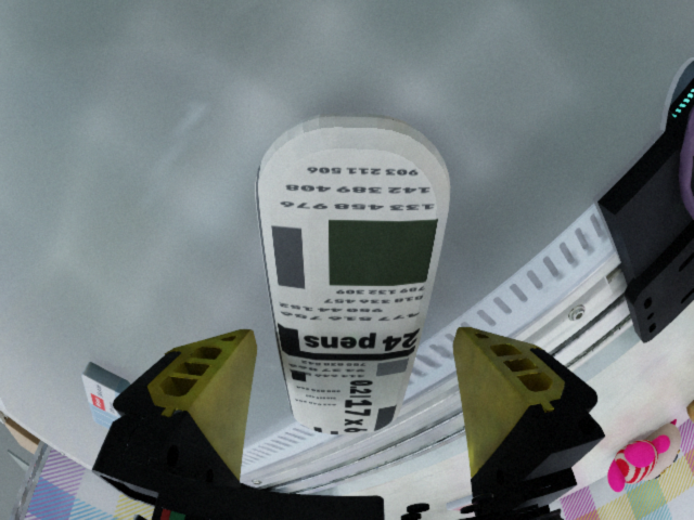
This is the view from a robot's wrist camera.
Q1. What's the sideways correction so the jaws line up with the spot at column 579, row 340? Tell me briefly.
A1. Should be 6.0 inches right.

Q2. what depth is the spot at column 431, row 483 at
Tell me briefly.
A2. Close to 12.4 inches.

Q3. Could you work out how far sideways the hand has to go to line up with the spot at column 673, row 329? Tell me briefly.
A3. 11.4 inches right or so.

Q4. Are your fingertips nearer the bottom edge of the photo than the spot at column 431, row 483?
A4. No.

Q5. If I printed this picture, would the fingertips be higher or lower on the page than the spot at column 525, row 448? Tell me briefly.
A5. In the picture, the fingertips appear higher than the spot at column 525, row 448.

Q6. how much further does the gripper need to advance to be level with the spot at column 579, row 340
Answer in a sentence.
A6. The spot at column 579, row 340 is 0.8 inches ahead.

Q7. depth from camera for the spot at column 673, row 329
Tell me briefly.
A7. Maybe 7.1 inches.

